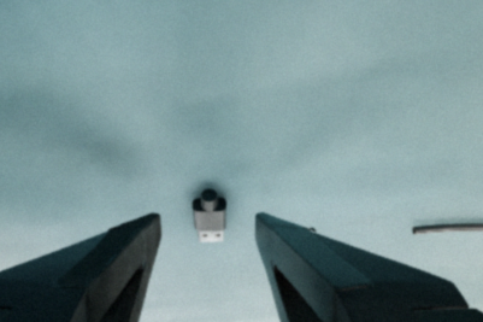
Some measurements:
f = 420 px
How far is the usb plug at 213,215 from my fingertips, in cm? 1.5
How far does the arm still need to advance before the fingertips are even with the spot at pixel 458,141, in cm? 0.6
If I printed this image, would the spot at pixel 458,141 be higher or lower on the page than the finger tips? higher
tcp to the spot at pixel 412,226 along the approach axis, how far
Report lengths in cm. 3.3
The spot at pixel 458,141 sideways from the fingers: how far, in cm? right 8.9
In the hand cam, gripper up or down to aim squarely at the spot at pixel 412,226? down
